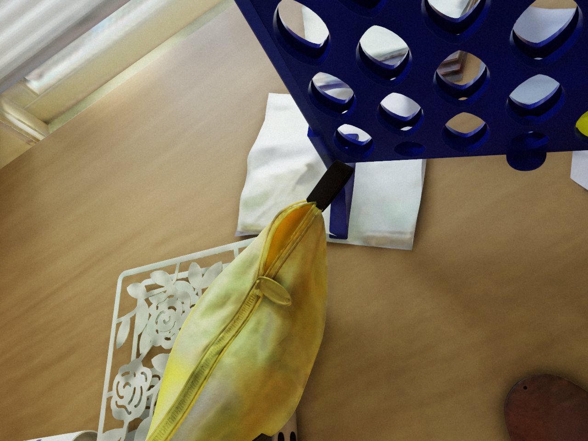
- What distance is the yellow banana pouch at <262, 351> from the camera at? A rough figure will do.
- ~26 cm
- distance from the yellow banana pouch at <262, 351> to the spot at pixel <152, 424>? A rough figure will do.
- ~8 cm
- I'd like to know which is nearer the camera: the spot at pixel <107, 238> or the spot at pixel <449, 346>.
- the spot at pixel <449, 346>
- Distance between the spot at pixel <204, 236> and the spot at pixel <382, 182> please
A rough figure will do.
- ~18 cm
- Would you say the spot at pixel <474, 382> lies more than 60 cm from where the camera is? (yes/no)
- no
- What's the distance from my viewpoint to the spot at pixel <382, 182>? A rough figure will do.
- ~34 cm
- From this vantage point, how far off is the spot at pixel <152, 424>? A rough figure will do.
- ~25 cm
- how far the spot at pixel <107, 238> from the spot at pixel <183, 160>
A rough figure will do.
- ~12 cm
